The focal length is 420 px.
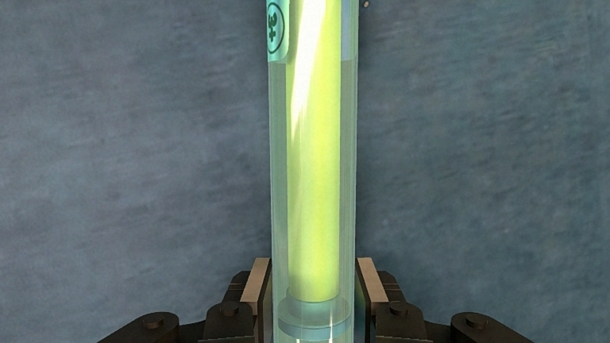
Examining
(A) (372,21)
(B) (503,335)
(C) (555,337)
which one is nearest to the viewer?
(B) (503,335)

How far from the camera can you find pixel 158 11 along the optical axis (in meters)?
0.15

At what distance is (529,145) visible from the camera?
0.526ft

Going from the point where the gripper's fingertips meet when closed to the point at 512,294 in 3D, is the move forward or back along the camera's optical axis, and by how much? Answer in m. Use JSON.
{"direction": "forward", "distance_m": 0.020}

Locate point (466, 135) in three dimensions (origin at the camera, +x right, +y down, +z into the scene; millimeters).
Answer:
(61, -14, 160)

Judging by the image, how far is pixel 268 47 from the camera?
13.0 centimetres

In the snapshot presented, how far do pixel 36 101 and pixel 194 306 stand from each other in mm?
100

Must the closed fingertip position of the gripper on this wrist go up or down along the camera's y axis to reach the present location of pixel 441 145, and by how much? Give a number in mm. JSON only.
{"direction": "up", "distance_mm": 52}

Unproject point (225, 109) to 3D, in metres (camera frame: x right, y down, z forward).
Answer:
(-0.030, -0.023, 0.159)

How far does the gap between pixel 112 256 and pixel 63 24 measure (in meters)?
0.09

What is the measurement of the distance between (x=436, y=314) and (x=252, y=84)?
4.64 inches

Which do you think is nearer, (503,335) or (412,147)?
(503,335)

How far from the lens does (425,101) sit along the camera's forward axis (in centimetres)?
15.8

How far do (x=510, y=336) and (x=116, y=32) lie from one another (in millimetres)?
158

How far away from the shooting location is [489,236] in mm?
167

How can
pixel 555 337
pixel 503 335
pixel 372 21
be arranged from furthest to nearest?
pixel 555 337
pixel 372 21
pixel 503 335

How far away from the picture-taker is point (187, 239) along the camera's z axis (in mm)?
168

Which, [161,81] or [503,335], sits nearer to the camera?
[503,335]

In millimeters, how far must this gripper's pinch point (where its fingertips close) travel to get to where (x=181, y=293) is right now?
58

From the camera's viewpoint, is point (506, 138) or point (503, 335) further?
point (506, 138)

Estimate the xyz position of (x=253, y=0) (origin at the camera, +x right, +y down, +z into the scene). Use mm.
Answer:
(-18, -62, 152)

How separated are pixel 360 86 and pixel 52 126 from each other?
0.388 feet

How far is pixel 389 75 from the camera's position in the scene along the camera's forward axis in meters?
0.16

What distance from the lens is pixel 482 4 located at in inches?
5.97

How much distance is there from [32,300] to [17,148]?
63 millimetres

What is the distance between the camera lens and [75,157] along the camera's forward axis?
163 mm

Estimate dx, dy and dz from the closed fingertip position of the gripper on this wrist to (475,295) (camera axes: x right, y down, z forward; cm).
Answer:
(6.6, 0.8, 2.0)
